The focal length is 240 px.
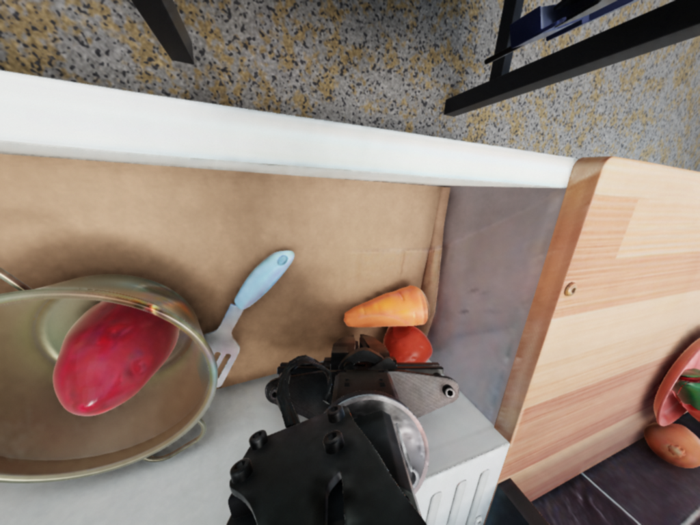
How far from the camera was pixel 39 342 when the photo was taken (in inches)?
4.66

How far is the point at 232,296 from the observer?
0.487 ft

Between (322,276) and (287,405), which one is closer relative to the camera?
(287,405)

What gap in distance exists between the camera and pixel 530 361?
134mm

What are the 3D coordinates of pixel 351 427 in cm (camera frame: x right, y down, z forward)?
(0.0, 4.5, 6.6)

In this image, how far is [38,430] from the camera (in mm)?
110

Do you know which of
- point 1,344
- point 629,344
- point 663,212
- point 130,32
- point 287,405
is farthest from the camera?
point 130,32

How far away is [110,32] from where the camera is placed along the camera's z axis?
396 mm

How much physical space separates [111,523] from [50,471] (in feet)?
0.11

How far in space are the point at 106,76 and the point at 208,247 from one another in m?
0.52

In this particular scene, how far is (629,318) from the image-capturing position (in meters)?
0.15

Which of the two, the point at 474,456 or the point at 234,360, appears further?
the point at 234,360

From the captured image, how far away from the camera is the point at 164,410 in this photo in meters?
0.13

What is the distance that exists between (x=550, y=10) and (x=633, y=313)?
20.4 cm

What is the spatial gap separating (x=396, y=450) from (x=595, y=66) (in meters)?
0.58

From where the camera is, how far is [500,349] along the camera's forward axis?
0.499 ft

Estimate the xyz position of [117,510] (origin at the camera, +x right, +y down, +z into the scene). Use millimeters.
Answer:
(-102, 109, 108)
